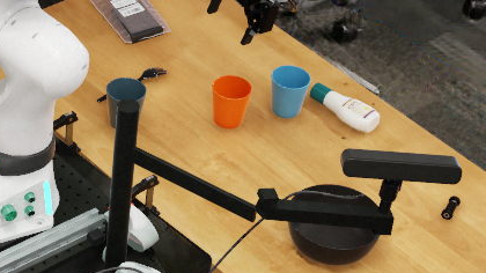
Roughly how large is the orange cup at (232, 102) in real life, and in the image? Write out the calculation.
Actual size ~ 10.3 cm
Edges: (232, 75), (232, 128)
Apparent size = 128 - 75 = 53 px
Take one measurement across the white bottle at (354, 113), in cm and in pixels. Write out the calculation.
Actual size ~ 11.7 cm
Edges: (324, 98), (377, 124)
Apparent size = sqrt((377 - 324)**2 + (124 - 98)**2) = 59 px
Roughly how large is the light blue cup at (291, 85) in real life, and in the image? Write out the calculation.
Actual size ~ 10.1 cm
Edges: (291, 66), (291, 117)
Apparent size = 117 - 66 = 51 px
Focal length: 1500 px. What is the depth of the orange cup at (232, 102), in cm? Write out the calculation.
Distance = focal length * actual size / apparent size = 1500 * 10.3 / 53 = 291.5 cm
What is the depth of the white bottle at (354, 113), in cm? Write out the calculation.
Distance = focal length * actual size / apparent size = 1500 * 11.7 / 59 = 297.5 cm
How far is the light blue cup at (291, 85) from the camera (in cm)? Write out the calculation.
Distance = focal length * actual size / apparent size = 1500 * 10.1 / 51 = 297.1 cm
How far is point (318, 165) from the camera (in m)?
2.836
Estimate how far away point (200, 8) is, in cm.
319.7
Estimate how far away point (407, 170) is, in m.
2.197
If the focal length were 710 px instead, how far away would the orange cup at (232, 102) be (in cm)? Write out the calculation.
Distance = focal length * actual size / apparent size = 710 * 10.3 / 53 = 138.0 cm
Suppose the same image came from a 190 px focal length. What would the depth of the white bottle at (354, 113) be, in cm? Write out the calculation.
Distance = focal length * actual size / apparent size = 190 * 11.7 / 59 = 37.7 cm
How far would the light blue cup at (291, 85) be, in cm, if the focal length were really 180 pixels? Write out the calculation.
Distance = focal length * actual size / apparent size = 180 * 10.1 / 51 = 35.6 cm
